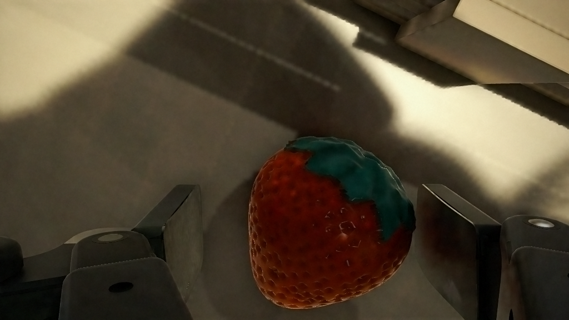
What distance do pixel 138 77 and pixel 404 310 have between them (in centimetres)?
11.7

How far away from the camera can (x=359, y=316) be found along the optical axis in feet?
0.483

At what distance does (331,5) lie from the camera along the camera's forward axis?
0.129m

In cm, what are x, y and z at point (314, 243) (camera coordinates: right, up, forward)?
(0.7, -1.9, 9.8)

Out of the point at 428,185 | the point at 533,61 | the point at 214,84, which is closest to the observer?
the point at 533,61

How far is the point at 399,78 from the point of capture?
0.133 m

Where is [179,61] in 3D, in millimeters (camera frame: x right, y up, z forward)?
(-33, 31, 133)

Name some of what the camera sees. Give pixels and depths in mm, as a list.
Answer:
- red strawberry (344, 216): 97 mm

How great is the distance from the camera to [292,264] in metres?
0.102

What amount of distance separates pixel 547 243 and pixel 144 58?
11.6cm

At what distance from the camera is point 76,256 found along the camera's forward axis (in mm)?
64

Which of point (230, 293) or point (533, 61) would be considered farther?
point (230, 293)

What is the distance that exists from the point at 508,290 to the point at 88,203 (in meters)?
0.127

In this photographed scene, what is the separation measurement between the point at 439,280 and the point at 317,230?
0.101 feet

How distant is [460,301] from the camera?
89 mm

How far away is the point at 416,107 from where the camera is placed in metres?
0.134

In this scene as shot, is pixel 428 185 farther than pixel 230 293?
No

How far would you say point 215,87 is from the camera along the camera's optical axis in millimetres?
134
